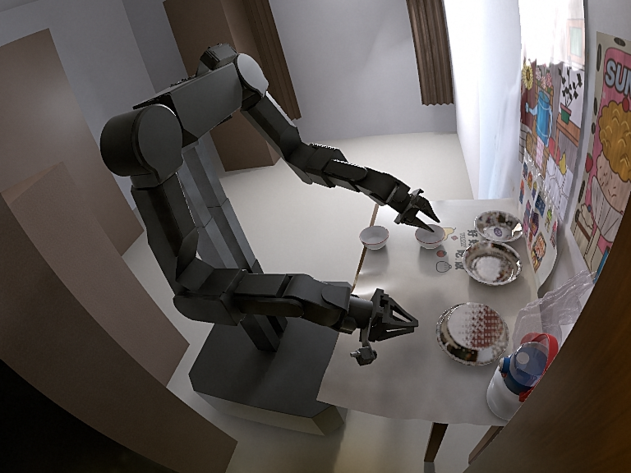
Tell me: the spot at [279, 444] or the silver steel plate located at [491, 272], which is nearer the camera? Reply in plain English.
Answer:
I'd say the silver steel plate located at [491, 272].
From this vantage point, how far off is the spot at [601, 294], in mm? Reply in plain English.
Answer:
That's 170 mm.
distance from camera to the white bowl located at [370, 237], in mm? Reply in plain English.
Answer:
It's about 950 mm away.
Does the spot at [164, 306] lie beyond 1000 mm of the camera?
Answer:
Yes.
Ranking the spot at [284, 207] and the spot at [343, 259] by distance from the camera, which comes out farther? Reply in plain English.
Answer:
The spot at [284, 207] is further.
